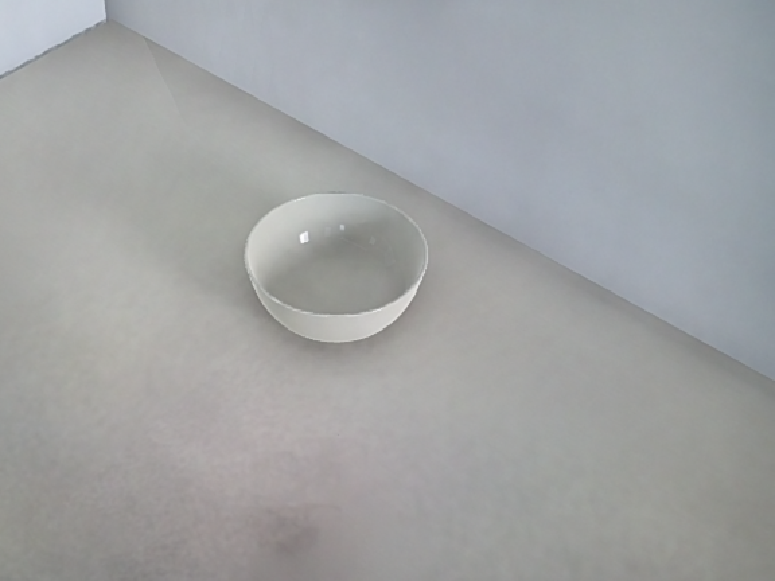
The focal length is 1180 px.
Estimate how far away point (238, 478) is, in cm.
72.3
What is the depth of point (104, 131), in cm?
97.7
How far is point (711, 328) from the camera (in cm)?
77.6
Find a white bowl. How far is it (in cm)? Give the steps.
Position in the image: (353, 254)
Endpoints: (246, 266), (426, 266)
Size in pixels = 426 - 246 = 180 px
Actual size ≈ 12.0 cm
Depth = focal length * actual size / size in pixels = 1180 * 12.0 / 180 = 78.7 cm
